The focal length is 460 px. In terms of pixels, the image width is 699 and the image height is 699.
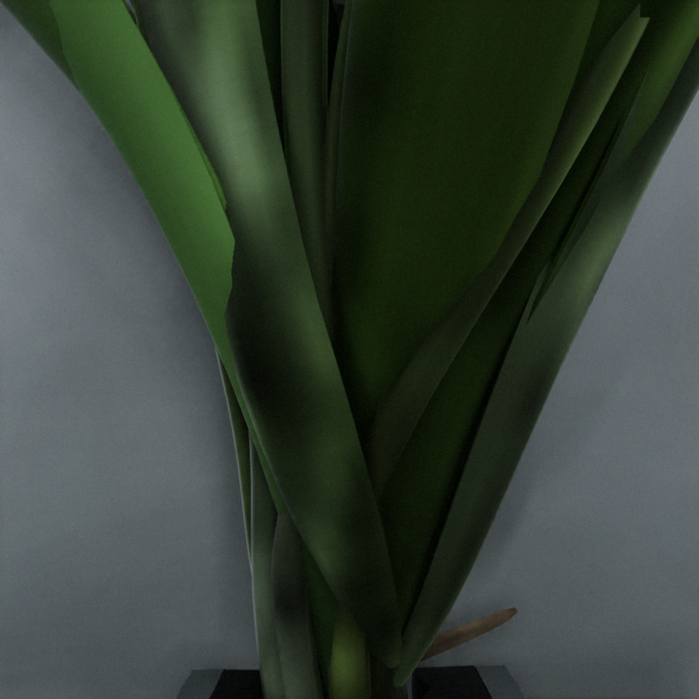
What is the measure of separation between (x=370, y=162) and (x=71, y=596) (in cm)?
10.9

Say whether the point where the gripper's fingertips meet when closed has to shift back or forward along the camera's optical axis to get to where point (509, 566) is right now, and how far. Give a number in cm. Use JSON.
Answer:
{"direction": "forward", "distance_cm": 2.5}

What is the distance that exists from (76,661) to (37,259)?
0.089m

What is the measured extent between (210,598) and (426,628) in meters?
0.057

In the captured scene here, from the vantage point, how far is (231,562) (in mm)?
99

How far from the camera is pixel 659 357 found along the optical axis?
0.107m

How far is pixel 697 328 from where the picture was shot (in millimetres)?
108

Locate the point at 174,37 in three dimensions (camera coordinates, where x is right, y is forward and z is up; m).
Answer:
(-0.019, 0.049, 0.033)

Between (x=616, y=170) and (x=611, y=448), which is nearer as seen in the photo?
(x=616, y=170)

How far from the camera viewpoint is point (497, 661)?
98 millimetres

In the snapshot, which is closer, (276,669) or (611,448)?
(276,669)

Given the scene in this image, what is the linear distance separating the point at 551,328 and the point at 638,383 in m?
0.074

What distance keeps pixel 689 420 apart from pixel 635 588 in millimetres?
40

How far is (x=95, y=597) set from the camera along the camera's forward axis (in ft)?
0.321

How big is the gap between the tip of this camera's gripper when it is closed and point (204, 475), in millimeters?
52

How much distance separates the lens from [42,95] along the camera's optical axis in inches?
4.44

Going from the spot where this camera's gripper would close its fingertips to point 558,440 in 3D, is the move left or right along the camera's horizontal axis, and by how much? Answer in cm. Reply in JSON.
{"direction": "right", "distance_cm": 4.8}

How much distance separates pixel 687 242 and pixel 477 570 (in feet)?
0.304

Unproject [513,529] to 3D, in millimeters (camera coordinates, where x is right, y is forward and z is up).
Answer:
(36, 101, -40)

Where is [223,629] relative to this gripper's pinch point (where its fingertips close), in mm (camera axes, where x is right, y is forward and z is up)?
(-27, 23, -1)

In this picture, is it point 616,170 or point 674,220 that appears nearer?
point 616,170

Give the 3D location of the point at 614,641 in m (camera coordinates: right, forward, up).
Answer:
(0.057, 0.099, -0.063)

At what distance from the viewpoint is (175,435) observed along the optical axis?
103mm

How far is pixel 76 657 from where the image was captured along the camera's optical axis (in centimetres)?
9.6

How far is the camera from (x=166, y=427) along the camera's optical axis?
0.337 feet
